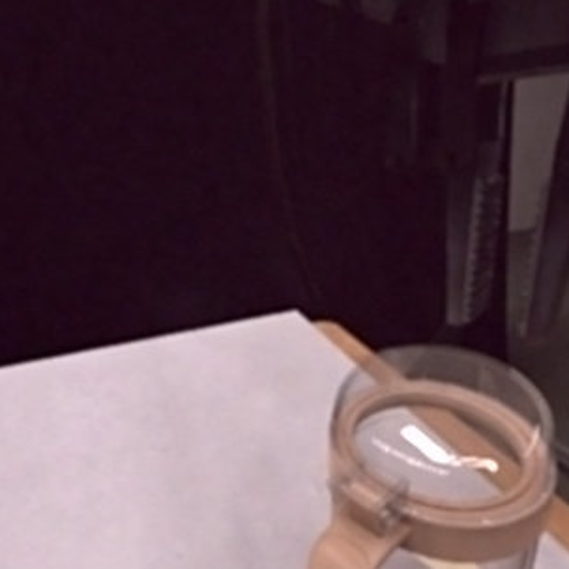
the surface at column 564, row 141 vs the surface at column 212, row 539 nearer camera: The surface at column 564, row 141
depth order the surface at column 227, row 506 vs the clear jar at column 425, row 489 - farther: The surface at column 227, row 506
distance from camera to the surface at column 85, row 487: 26.1cm
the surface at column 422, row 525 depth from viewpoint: 11.9cm
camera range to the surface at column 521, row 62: 12.1cm
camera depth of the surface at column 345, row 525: 12.2cm
